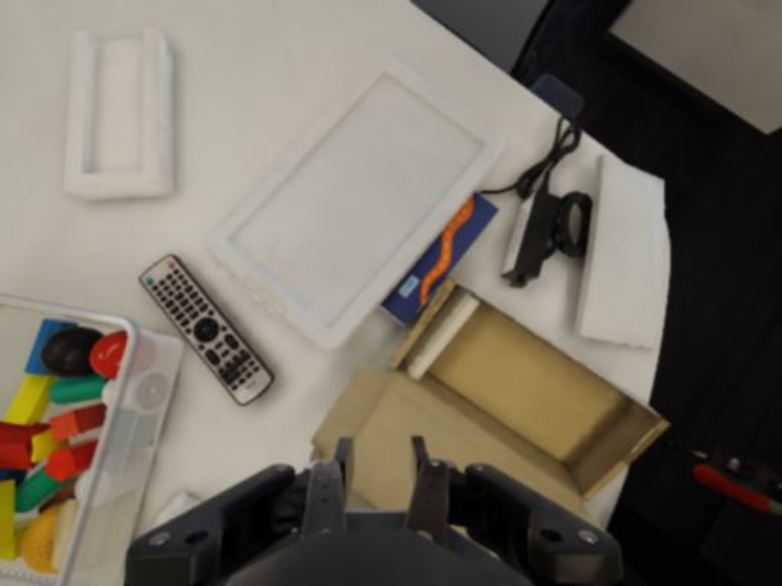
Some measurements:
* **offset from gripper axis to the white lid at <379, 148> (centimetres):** left: 0.9, then up: 29.1
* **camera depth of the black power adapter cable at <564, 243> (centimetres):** 37.9
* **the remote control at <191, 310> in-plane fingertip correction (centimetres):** left: 23.2, then up: 9.5
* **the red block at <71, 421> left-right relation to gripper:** left
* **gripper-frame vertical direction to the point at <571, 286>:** up
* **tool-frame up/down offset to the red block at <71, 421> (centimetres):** down: 2.4
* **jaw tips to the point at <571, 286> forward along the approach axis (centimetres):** 22.0
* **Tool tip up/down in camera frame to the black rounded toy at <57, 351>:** up
